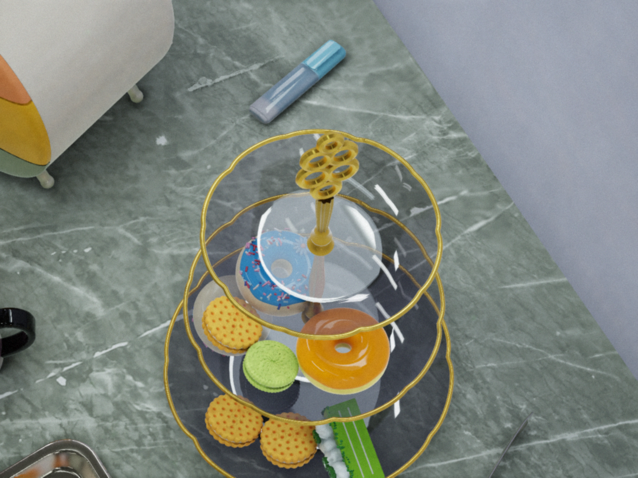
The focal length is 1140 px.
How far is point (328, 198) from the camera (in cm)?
73.4
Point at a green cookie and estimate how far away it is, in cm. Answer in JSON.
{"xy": [274, 359], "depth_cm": 84.7}
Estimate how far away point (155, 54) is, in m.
1.014
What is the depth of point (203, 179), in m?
1.080
